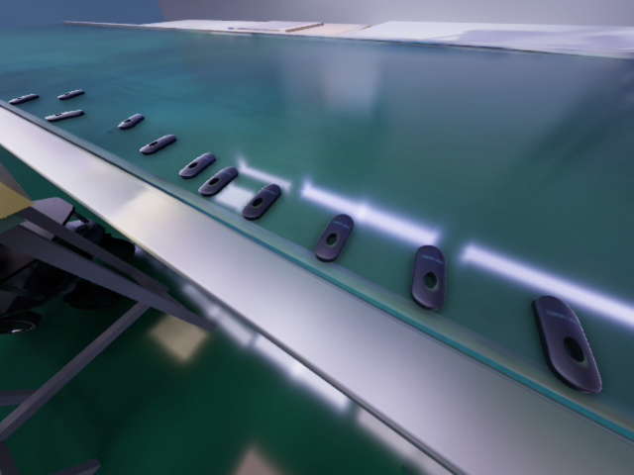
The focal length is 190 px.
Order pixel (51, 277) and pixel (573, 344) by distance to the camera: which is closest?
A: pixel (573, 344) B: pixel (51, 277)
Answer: A
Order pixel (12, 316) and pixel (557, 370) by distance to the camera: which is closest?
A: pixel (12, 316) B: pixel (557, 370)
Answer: B
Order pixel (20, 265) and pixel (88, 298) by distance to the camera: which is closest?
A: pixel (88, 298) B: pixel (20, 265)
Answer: B
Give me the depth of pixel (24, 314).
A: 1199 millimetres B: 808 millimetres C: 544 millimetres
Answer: B
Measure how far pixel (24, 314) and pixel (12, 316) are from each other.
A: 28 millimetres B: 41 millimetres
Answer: A
